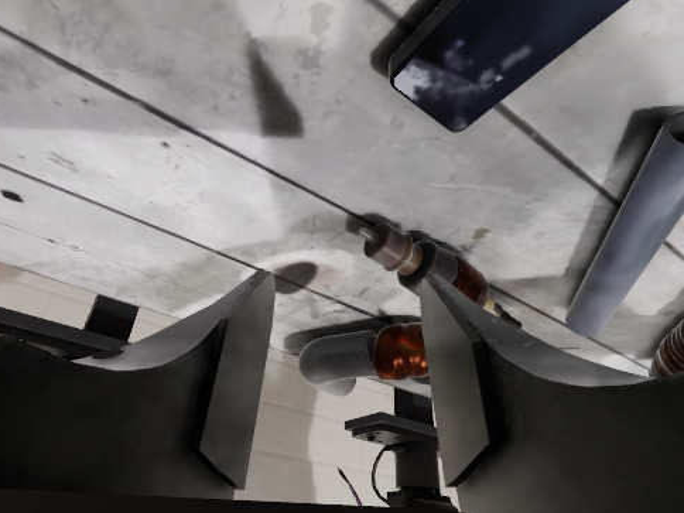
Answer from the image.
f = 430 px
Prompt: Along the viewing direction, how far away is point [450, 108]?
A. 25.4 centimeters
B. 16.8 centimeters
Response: B. 16.8 centimeters

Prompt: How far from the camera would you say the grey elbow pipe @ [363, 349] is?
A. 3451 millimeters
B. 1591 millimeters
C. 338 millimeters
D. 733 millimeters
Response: C. 338 millimeters

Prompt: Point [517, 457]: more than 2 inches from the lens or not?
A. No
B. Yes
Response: B. Yes

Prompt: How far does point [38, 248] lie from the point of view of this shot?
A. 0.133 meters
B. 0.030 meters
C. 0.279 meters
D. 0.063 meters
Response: C. 0.279 meters

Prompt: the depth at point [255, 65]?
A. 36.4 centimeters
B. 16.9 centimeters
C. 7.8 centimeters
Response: B. 16.9 centimeters

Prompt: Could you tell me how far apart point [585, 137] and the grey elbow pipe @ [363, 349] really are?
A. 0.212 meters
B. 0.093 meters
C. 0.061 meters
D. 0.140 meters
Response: A. 0.212 meters

